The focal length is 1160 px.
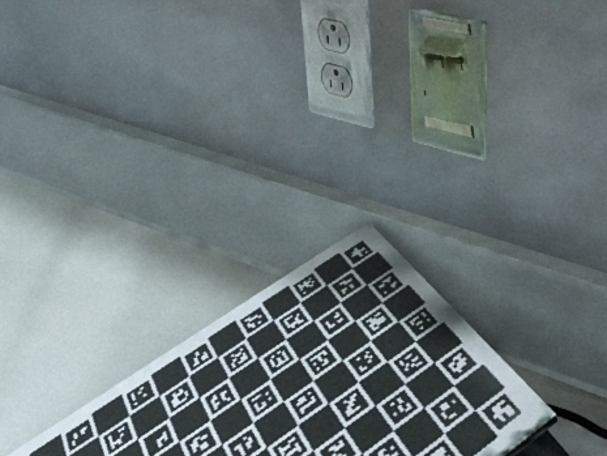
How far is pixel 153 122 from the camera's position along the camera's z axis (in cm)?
117.9

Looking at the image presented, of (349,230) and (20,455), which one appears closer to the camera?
(20,455)

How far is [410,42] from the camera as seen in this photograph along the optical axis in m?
0.917

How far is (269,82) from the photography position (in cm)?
104.6

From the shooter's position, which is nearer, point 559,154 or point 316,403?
point 316,403

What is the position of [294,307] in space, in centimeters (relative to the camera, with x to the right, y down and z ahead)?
(-0.7, 6.4, 92.9)

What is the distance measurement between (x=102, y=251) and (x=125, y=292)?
87 millimetres

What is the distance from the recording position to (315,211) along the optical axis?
1.052 m

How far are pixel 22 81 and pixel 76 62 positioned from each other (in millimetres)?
107

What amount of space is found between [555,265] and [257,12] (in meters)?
0.340

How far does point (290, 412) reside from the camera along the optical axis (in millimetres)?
813

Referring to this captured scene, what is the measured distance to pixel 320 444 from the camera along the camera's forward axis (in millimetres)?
772

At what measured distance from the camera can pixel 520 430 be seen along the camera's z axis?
72.1 cm

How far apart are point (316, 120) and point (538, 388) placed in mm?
304

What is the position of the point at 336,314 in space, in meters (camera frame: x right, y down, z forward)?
(0.025, 0.067, 0.902)

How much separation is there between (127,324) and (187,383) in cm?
19.4

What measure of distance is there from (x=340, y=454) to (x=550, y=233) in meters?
0.273

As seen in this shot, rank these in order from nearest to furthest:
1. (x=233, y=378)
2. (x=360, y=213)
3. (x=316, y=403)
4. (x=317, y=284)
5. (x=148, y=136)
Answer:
(x=316, y=403) < (x=233, y=378) < (x=317, y=284) < (x=360, y=213) < (x=148, y=136)

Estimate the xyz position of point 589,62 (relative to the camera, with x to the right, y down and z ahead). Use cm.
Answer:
(20.4, -11.8, 82.5)

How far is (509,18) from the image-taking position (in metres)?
0.853

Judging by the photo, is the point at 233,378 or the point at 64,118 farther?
the point at 64,118

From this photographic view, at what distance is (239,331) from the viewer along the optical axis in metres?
0.925

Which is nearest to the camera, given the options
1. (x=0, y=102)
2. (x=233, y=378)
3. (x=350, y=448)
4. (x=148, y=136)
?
(x=350, y=448)
